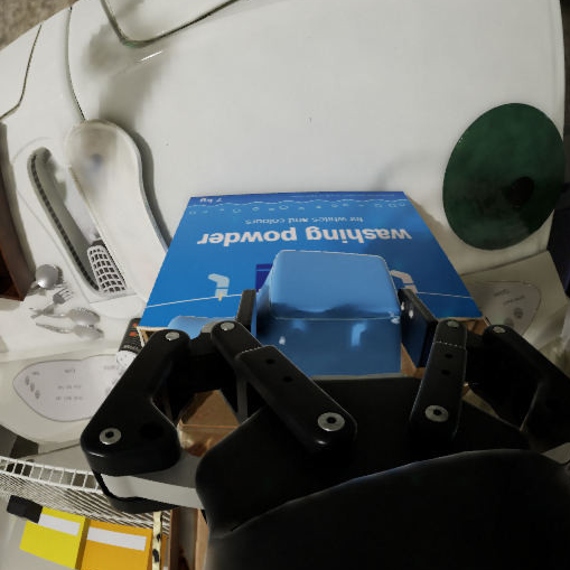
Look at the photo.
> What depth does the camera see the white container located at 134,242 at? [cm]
Estimated at 47.7 centimeters.
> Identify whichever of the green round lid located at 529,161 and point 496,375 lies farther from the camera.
I think the green round lid located at 529,161.
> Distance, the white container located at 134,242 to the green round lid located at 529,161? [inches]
It's about 23.0 inches.
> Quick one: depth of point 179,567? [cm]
Approximately 26.8 centimeters.
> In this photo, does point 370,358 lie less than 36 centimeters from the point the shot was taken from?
yes
